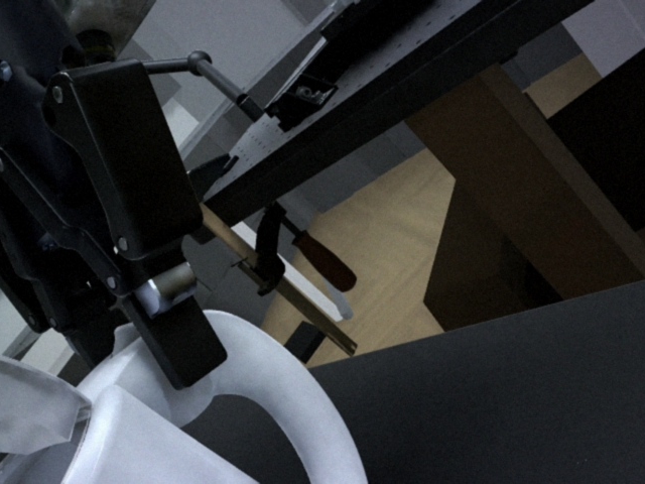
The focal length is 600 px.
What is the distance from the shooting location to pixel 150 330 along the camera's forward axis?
196mm

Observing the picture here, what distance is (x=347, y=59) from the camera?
566mm

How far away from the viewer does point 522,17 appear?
0.38 metres

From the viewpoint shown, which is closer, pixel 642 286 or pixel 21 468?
pixel 21 468

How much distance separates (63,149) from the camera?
19.4cm

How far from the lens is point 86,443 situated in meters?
0.16

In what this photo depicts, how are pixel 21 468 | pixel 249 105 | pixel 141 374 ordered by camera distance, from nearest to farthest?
1. pixel 141 374
2. pixel 21 468
3. pixel 249 105

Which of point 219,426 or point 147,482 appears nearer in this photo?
point 147,482

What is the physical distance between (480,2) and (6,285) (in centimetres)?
31.6

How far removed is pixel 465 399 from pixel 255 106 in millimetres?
552

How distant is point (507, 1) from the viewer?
1.224ft

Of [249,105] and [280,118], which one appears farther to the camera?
[249,105]

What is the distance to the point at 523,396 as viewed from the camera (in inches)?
12.22

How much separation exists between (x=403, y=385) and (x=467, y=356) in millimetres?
49

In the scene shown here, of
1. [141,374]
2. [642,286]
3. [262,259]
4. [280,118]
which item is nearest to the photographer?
[141,374]

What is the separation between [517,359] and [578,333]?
36 mm

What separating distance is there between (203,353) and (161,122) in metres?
0.08

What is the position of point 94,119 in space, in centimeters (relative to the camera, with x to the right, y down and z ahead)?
(-6.5, -3.5, 16.8)

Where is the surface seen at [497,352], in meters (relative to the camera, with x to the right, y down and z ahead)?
(0.101, 0.064, 0.348)

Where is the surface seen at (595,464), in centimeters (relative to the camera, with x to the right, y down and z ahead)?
(11.5, 9.4, 25.6)

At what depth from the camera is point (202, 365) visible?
204 millimetres

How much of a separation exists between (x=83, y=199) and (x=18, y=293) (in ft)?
0.24

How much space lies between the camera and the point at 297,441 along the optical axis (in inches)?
10.12
